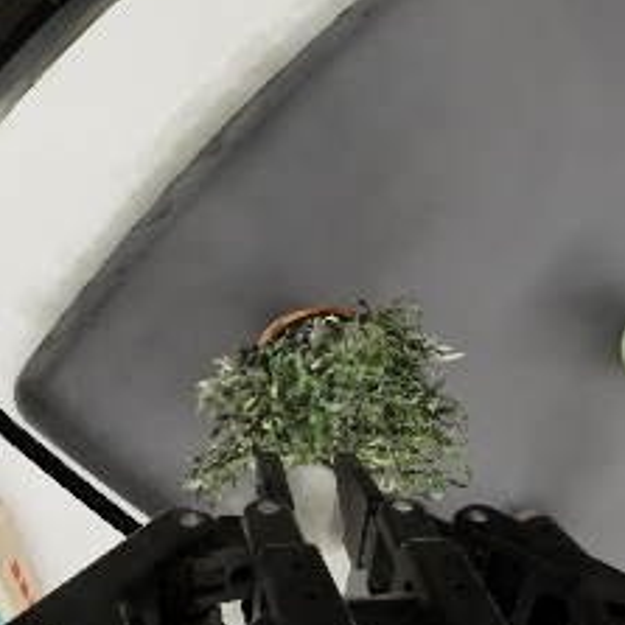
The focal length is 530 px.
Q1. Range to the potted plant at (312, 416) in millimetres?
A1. 246 mm

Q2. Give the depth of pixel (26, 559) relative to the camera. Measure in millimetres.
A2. 350 mm

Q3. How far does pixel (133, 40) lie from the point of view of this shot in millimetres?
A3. 315 mm

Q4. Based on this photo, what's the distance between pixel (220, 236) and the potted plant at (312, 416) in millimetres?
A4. 150 mm

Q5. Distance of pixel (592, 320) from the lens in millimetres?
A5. 412 mm

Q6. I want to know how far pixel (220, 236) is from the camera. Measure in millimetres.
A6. 343 mm

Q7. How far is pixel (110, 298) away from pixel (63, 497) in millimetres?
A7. 163 mm

